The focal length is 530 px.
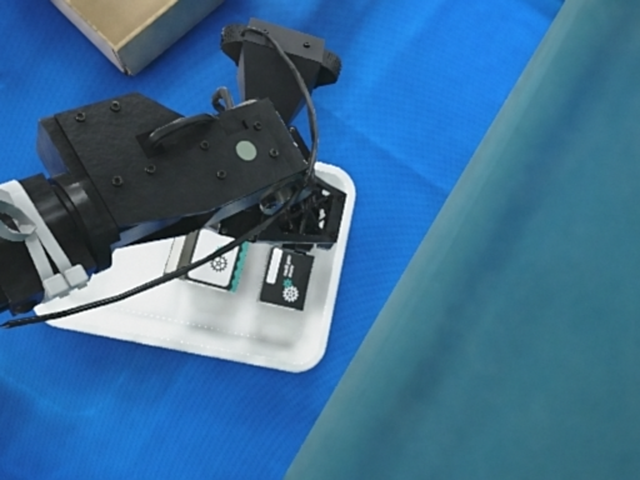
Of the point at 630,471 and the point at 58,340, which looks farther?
the point at 58,340

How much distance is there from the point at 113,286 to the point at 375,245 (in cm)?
29.4

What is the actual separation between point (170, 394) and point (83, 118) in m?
0.40

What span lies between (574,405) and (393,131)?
422 mm

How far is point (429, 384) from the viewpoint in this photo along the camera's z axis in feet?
1.55

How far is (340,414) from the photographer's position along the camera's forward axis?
562 mm

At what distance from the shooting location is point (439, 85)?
0.67 meters

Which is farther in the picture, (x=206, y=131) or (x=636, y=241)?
(x=636, y=241)

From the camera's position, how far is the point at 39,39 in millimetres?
588

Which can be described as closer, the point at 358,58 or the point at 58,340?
the point at 58,340

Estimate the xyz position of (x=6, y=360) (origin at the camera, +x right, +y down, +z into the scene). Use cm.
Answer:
(-31.8, 12.2, 54.1)

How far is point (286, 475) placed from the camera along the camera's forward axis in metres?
0.56

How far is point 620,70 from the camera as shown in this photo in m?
0.50

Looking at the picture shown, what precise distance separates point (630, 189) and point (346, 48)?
1.284 ft

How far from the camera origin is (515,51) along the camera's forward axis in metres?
0.69

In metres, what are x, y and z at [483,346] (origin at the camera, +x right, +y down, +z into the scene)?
(0.130, 0.085, 0.426)

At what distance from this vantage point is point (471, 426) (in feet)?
1.22

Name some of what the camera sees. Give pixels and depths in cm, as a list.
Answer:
- black box (279, 288): 53.9 cm
